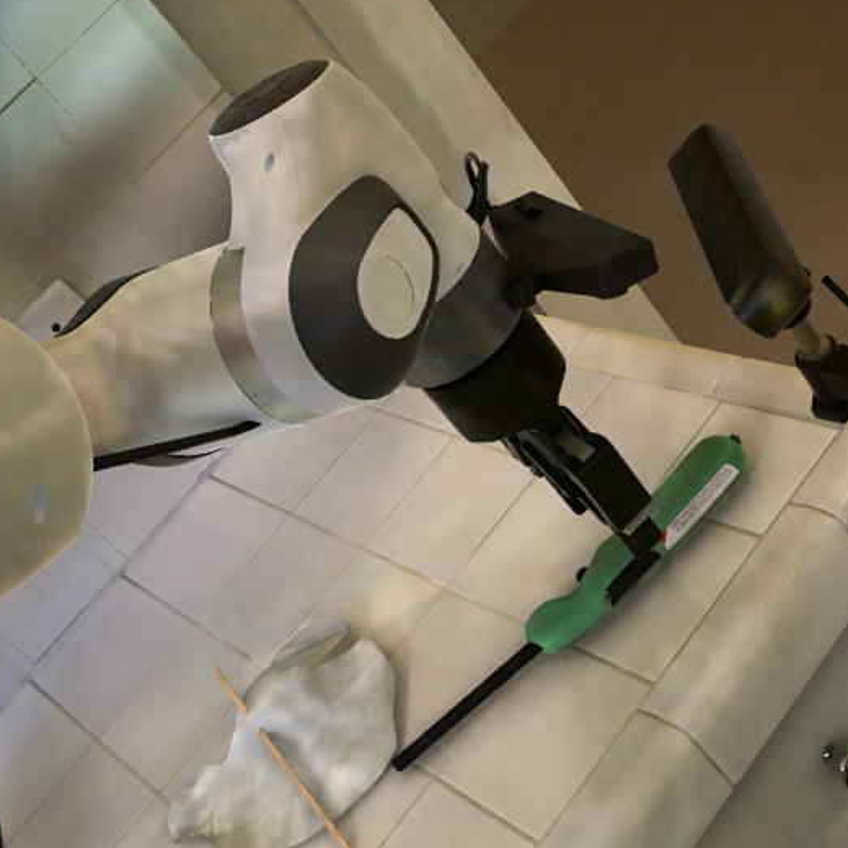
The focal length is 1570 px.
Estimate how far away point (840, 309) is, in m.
2.564
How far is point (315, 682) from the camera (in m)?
1.032
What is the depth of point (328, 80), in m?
0.754
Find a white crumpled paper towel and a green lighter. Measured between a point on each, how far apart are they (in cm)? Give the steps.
White crumpled paper towel: at (336, 754), depth ≈ 99.3 cm
Green lighter: at (550, 627), depth ≈ 96.2 cm
Gap in the image plane ≈ 16.0 cm
Depth gap = 99.3 − 96.2 = 3.1 cm
Total distance = √(gap in the image plane² + depth gap²) = √(16.0² + 3.1²) = 16.3 cm
